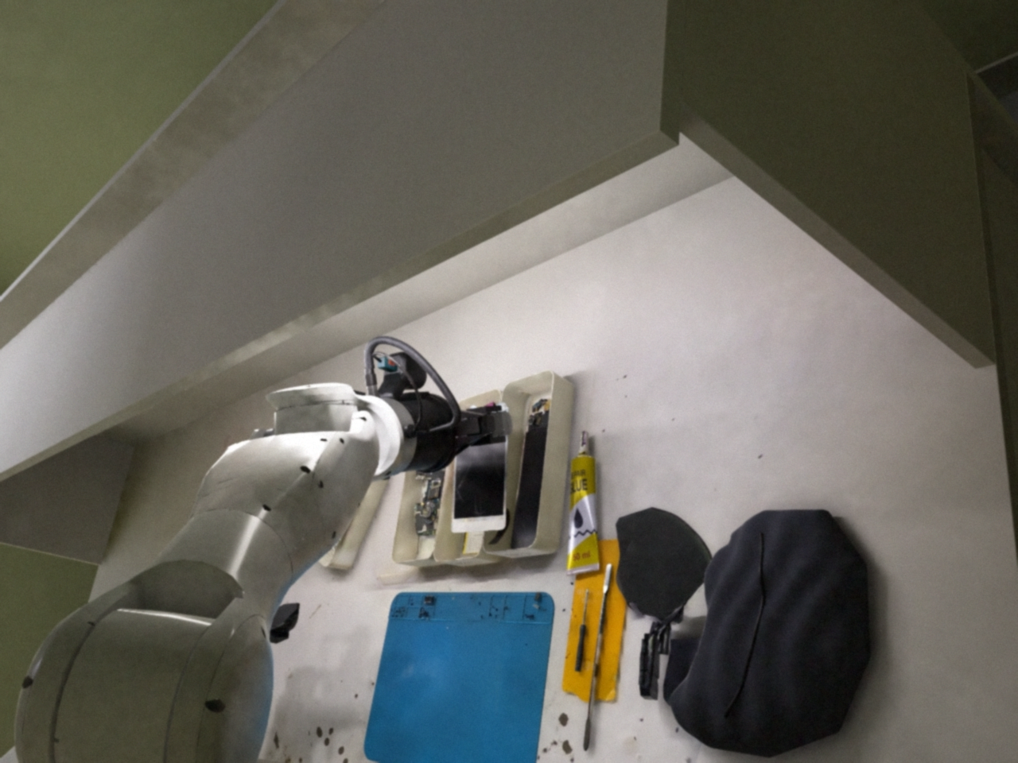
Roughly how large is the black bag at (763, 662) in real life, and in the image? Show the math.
Real span ≈ 20.7 cm
Edges: (727, 751), (827, 511)
Apparent span = sqrt((827 - 727)^2 + (751 - 511)^2) = 260 px
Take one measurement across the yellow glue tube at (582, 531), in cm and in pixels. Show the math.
Real span ≈ 12.4 cm
Edges: (582, 454), (582, 573)
Apparent span = 573 - 454 = 119 px
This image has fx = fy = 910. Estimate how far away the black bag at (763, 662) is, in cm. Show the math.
Distance from the camera = focal length * real span / apparent span = 910 * 20.7 / 260 = 72.5 cm
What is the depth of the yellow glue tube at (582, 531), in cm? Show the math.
Distance from the camera = focal length * real span / apparent span = 910 * 12.4 / 119 = 94.8 cm
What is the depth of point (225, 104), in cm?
96.6
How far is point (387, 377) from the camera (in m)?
0.897
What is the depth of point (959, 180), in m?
0.731
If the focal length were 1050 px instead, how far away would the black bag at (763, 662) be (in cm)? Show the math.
Distance from the camera = focal length * real span / apparent span = 1050 * 20.7 / 260 = 83.6 cm
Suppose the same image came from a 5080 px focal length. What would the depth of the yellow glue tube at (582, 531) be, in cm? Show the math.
Distance from the camera = focal length * real span / apparent span = 5080 * 12.4 / 119 = 529.3 cm
